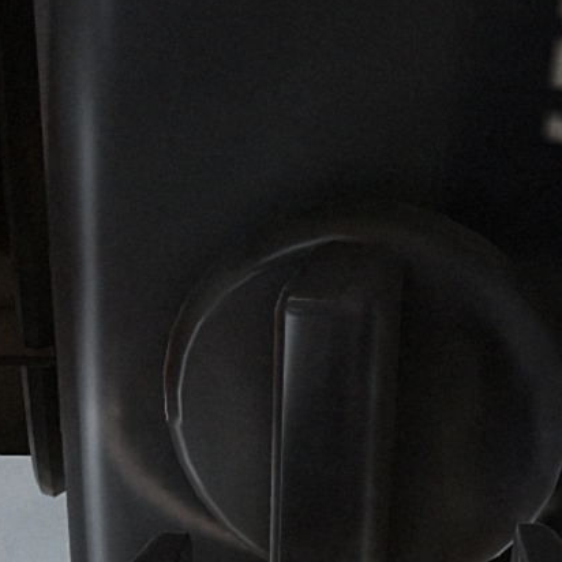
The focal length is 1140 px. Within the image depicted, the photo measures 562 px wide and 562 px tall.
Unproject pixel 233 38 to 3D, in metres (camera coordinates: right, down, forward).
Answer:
(-0.006, -0.029, 0.136)

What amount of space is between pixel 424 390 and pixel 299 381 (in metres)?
0.018

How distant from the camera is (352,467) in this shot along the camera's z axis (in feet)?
0.357

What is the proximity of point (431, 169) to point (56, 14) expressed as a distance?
0.162 ft

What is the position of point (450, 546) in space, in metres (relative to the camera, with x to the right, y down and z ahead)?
(0.019, 0.029, 0.125)

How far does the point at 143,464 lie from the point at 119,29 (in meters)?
0.056

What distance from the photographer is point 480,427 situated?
119 mm

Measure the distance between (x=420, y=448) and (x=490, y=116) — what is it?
39mm

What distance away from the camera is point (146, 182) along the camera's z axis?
14.1 centimetres

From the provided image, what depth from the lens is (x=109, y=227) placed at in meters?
0.143

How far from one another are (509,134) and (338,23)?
0.024 m

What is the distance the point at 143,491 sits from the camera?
0.152 metres

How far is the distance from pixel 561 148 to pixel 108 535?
0.256 feet

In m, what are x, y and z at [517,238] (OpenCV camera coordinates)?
(0.028, -0.005, 0.132)

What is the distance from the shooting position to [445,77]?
13.1 centimetres

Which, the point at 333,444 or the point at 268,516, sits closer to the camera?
the point at 333,444

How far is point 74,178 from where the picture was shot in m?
0.143

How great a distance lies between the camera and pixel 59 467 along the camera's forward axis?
0.253 m

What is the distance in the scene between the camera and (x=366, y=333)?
0.104 meters
